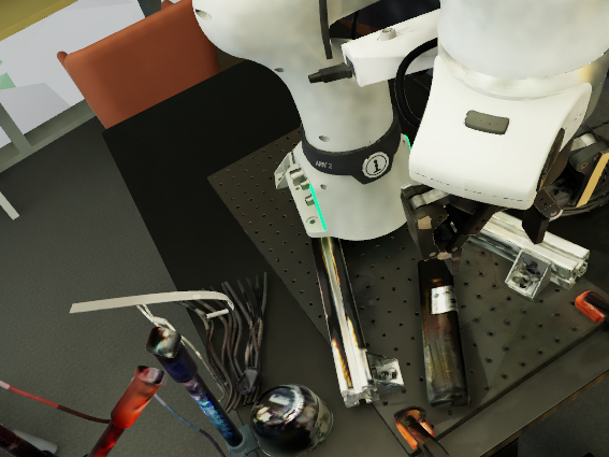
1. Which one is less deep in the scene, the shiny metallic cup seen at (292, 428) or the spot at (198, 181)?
The shiny metallic cup seen at (292, 428) is closer.
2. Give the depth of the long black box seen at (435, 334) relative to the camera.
Estimated at 67.4 centimeters.
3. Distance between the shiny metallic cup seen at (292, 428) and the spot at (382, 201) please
roughly 29.7 centimeters
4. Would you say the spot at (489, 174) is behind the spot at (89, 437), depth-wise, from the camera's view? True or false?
false
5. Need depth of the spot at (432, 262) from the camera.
I'd say 74.8 centimeters.
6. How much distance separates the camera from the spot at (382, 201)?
About 73.5 centimeters from the camera.
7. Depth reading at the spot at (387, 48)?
37.0 centimeters.
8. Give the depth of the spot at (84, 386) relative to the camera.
185.1 centimeters.
